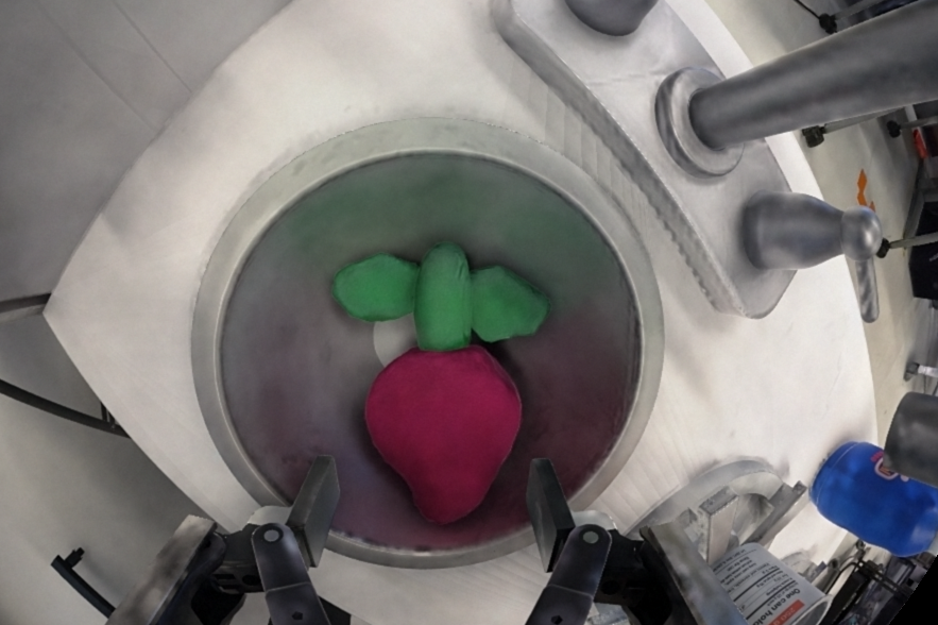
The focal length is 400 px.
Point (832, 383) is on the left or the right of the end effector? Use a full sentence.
Compared with the jaws, point (832, 383) is off to the right.
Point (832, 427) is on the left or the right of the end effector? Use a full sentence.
Compared with the jaws, point (832, 427) is off to the right.
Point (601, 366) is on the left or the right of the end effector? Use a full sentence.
Compared with the jaws, point (601, 366) is off to the right.
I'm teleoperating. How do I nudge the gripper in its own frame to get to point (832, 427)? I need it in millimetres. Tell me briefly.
Shift 248 millimeters right, 29 millimeters down and 7 millimeters forward.
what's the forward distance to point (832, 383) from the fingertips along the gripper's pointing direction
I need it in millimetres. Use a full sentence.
The axial distance from the jaws to point (832, 383) is 10 millimeters.
